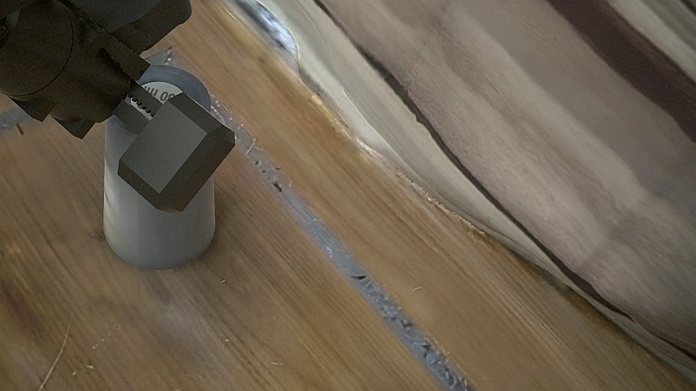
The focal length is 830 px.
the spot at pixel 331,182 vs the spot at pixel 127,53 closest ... the spot at pixel 127,53
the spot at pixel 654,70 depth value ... 56 cm
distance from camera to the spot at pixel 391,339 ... 67 cm
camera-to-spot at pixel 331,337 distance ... 66 cm
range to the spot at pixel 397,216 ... 75 cm
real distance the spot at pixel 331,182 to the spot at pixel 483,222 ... 14 cm
